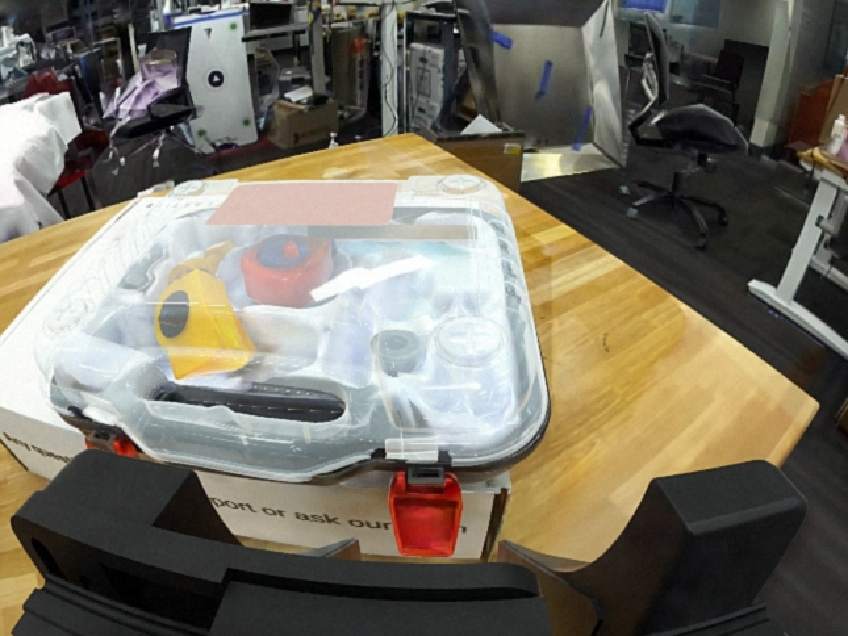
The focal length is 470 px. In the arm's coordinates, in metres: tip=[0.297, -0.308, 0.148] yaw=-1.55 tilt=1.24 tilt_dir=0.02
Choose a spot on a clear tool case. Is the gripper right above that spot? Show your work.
Clear tool case: pixel (331, 287)
Spot straight below the gripper: (430, 634)
Gap right in the picture: about -0.048 m
Gap up in the picture: about 0.116 m
Picture right, in the arm's axes = (cos(yaw), sin(yaw)) = (cos(-1.55), sin(-1.55)) = (0.021, -1.000)
Picture up, in the arm's axes = (-sin(yaw), cos(yaw)) = (1.000, 0.021)
Move = gap right * picture right + gap up * picture up = -0.048 * (0.021, -1.000) + 0.116 * (1.000, 0.021) = (0.115, 0.050) m
Goal = tip + move = (0.297, -0.308) + (0.115, 0.050) = (0.412, -0.258) m
Distance to move = sqrt(0.115^2 + 0.050^2) = 0.125 m
Lined up (within 0.02 m)? 0.125 >= 0.02, so no
